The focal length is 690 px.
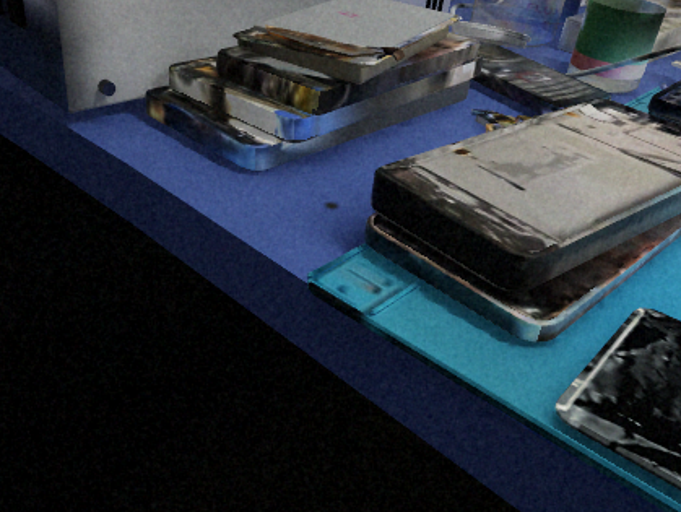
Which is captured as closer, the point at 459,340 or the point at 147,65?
the point at 459,340

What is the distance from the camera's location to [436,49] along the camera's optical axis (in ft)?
1.191

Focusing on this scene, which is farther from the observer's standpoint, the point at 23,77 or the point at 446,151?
the point at 23,77

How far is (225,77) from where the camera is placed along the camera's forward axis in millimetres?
325

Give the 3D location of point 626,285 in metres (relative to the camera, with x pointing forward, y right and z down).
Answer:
(0.254, 0.105, 0.011)

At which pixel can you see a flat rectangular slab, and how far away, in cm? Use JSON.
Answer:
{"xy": [330, 28], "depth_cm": 32.6}

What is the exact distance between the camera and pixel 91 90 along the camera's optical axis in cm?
31.9

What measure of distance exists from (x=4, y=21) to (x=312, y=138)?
16.3 centimetres

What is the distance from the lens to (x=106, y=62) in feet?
1.043

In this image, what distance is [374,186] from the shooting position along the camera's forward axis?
255 mm

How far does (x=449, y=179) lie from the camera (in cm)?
25.9

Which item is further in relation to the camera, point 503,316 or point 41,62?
point 41,62

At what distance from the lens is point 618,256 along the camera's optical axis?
0.257 metres

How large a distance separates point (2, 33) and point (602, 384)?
317 mm

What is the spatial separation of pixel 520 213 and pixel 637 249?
2.17 inches

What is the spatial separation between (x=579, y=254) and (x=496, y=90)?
0.206 m

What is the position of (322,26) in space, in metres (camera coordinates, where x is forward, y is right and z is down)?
(0.326, -0.008, -0.108)

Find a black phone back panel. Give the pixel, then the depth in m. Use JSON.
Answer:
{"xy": [663, 402], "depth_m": 0.196}

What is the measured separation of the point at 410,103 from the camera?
1.195 ft
